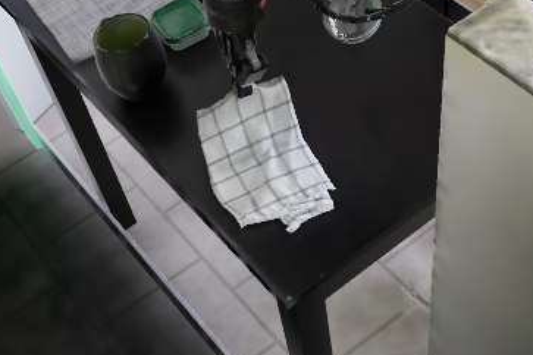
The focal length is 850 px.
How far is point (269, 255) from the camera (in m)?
1.13
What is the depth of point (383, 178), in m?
1.17
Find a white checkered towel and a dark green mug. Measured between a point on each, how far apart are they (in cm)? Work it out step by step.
White checkered towel: pixel (247, 157), depth: about 122.3 cm
Dark green mug: pixel (144, 66), depth: about 125.9 cm
Offset in the image plane: about 20.7 cm
Depth offset = 125.9 - 122.3 = 3.6 cm
Straight-line distance = sqrt(offset in the image plane^2 + depth offset^2) = sqrt(20.7^2 + 3.6^2) = 21.0 cm
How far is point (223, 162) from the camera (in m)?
1.22
